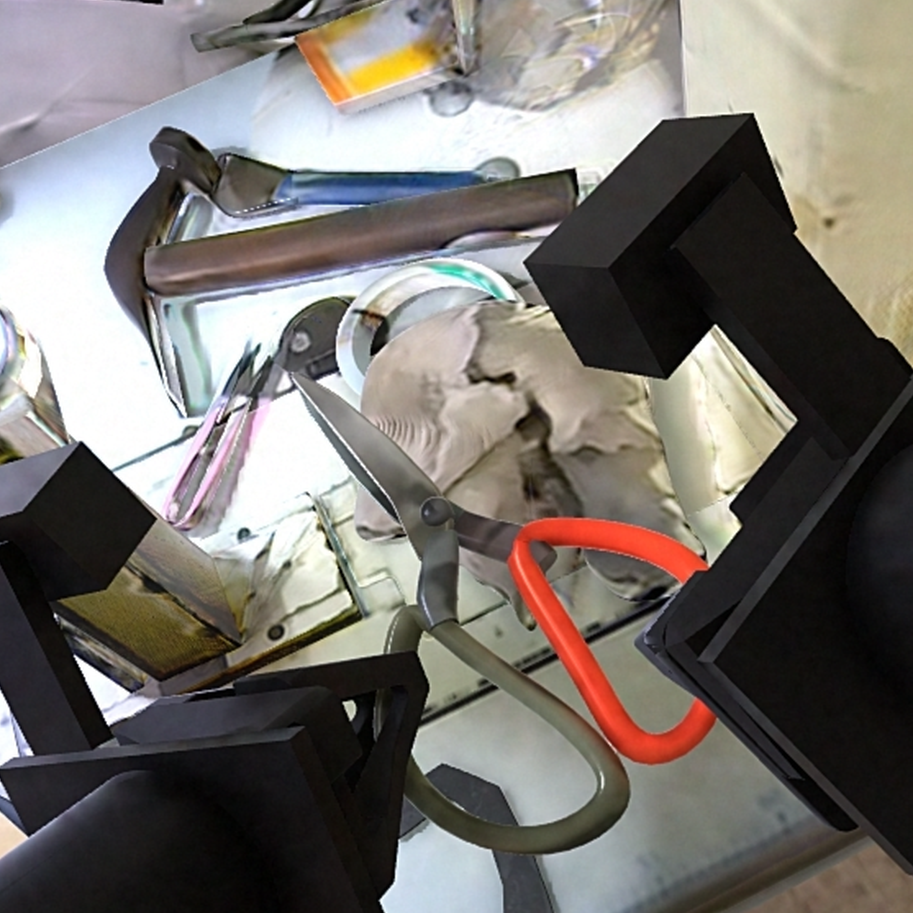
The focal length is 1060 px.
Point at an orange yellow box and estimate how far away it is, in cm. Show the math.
Position in the image: (353, 64)
Opposite edges: (318, 79), (460, 24)
Size in the image = sqrt((460 - 318)^2 + (79 - 24)^2) = 152 px
Real size: about 8.3 cm
Distance from the camera = focal length * real size / size in the image = 1060 * 8.3 / 152 = 57.9 cm
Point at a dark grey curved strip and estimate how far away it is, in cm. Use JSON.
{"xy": [523, 890], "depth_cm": 37.6}
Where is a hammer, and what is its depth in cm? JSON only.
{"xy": [135, 246], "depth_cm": 51.3}
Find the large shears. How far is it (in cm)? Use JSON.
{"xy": [381, 476], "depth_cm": 36.8}
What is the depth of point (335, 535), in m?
0.452
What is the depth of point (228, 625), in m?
0.421
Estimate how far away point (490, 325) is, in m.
0.461
